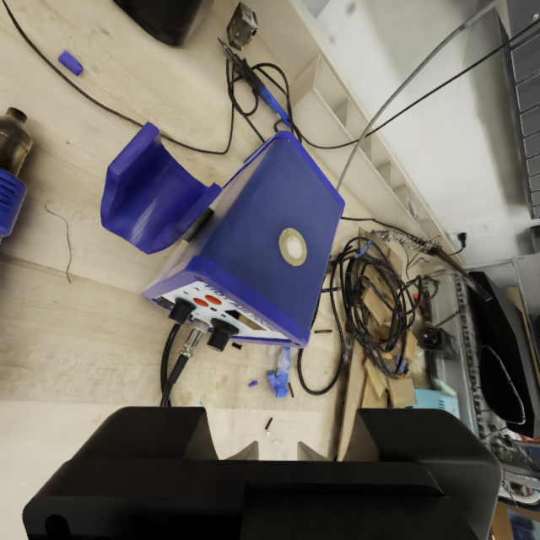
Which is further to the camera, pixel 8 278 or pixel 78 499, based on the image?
pixel 8 278

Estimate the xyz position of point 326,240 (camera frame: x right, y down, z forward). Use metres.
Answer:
(0.048, -0.025, 0.184)

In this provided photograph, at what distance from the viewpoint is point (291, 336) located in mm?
142

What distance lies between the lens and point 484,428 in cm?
52.5

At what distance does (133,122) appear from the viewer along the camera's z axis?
8.97 inches

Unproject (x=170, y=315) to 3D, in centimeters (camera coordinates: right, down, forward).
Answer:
(-7.5, 3.4, 16.4)

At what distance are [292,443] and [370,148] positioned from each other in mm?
579

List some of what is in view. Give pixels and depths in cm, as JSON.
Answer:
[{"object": "soldering iron holder", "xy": [425, 250], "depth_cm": 48.0}, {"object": "blue soldering station", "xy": [213, 280], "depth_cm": 11.2}, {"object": "small blue plastic scrap", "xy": [282, 382], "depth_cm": 29.1}, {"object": "blue handled soldering iron", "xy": [261, 86], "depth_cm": 36.4}, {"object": "metal cable connector", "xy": [193, 335], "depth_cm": 20.3}]

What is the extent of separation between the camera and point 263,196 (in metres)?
0.146

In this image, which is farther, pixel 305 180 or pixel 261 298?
pixel 305 180

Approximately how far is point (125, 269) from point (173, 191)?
0.332ft

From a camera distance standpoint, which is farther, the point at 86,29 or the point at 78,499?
the point at 86,29

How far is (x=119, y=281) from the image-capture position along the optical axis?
0.202 metres

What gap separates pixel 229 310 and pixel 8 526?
195 mm

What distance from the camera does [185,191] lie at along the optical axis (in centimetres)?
15.8

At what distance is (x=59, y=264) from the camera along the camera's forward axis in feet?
0.584

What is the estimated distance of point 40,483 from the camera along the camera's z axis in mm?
151

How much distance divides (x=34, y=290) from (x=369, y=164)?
55.5 cm
